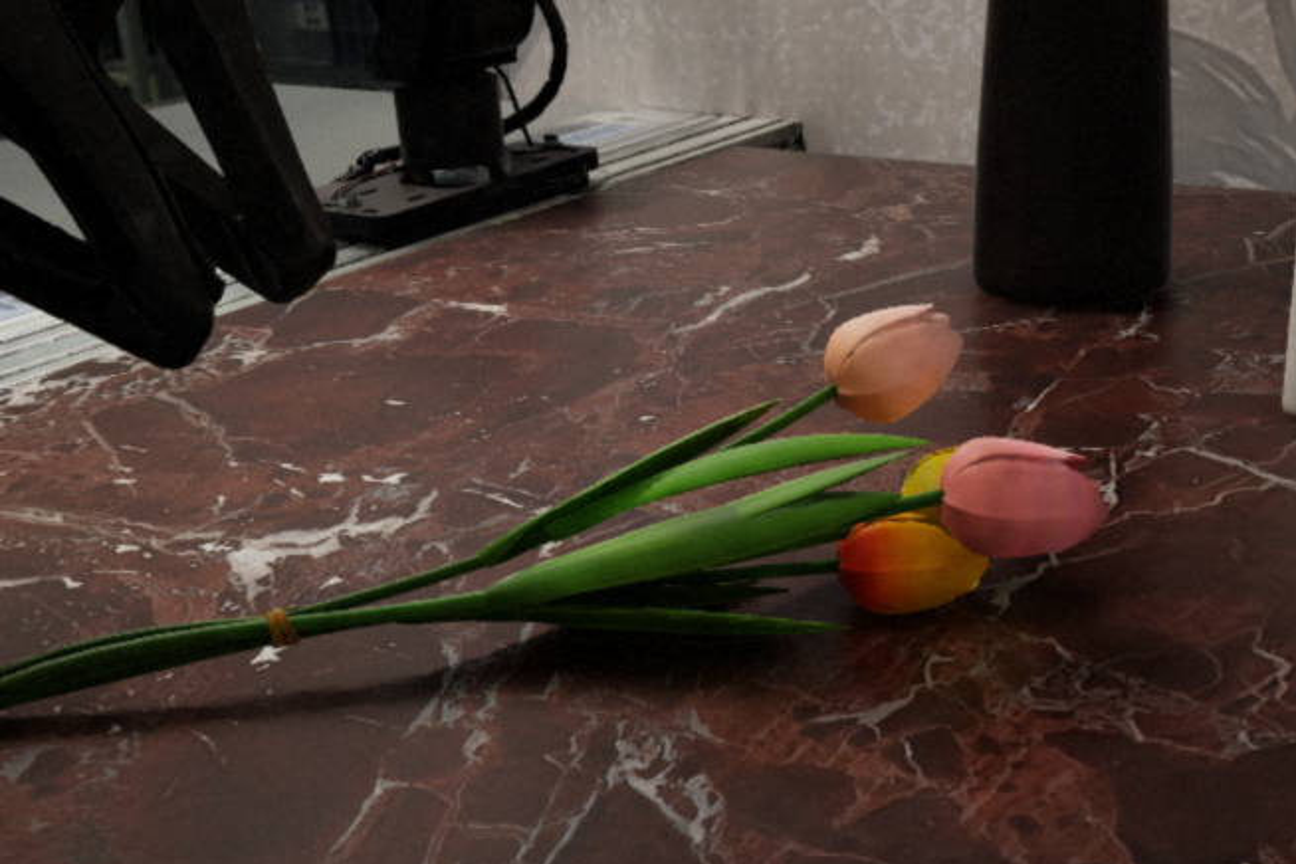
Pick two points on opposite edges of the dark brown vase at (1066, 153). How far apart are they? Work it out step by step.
Physical size ≈ 9.1 cm
Endpoints: (977, 153), (1172, 153)
Apparent size = 1172 − 977 = 195 px
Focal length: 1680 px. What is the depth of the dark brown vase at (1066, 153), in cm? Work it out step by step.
Depth = focal length × physical size ÷ apparent size = 1680 × 9.1 ÷ 195 = 78.4 cm
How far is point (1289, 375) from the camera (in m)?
0.648
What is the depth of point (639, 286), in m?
0.867
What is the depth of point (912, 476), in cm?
51.5
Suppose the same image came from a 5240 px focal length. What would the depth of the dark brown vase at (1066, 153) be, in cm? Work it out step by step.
Depth = focal length × physical size ÷ apparent size = 5240 × 9.1 ÷ 195 = 244.5 cm
